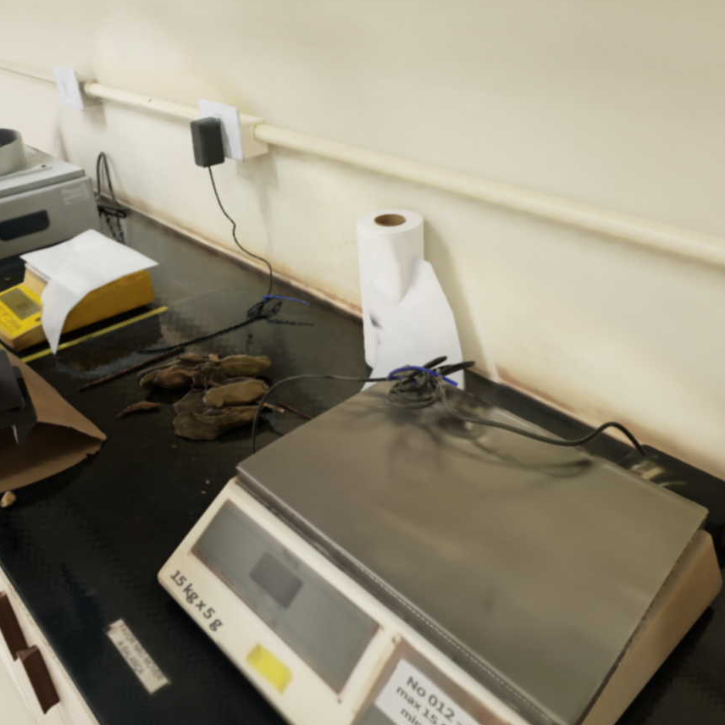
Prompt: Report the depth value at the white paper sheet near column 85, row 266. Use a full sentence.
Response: The white paper sheet near column 85, row 266 lies at roughly 112.6 cm from the camera.

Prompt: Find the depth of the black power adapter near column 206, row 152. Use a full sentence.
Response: In camera coordinates, the black power adapter near column 206, row 152 has a depth of 110.3 cm.

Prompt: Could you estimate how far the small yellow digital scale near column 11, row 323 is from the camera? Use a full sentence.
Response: The distance between the camera and the small yellow digital scale near column 11, row 323 comes out to 107.9 cm.

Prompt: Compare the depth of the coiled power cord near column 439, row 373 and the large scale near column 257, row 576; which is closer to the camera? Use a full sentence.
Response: In this photo, of the coiled power cord near column 439, row 373 and the large scale near column 257, row 576, the one closer to the camera is the large scale.

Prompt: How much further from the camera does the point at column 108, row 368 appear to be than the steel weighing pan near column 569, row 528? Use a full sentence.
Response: Seen from the camera, the point at column 108, row 368 lies further off than the steel weighing pan near column 569, row 528 by about 43.7 cm.

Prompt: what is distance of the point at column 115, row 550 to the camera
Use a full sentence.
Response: The scene depth at the point at column 115, row 550 is 71.4 cm.

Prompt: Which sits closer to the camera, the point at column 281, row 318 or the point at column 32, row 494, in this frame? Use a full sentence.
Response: Depth-wise, of the point at column 281, row 318 and the point at column 32, row 494, the nearer is the point at column 32, row 494.

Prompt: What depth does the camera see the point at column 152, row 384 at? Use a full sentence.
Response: In this image, the depth of the point at column 152, row 384 is roughly 95.7 cm.

